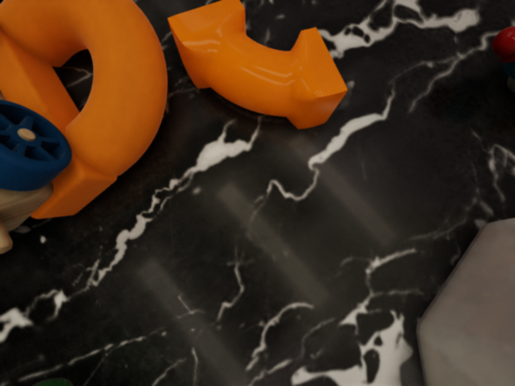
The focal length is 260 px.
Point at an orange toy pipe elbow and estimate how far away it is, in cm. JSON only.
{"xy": [224, 60], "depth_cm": 10.9}
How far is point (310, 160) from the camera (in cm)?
13.3
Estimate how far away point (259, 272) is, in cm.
12.3
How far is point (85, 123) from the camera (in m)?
0.099
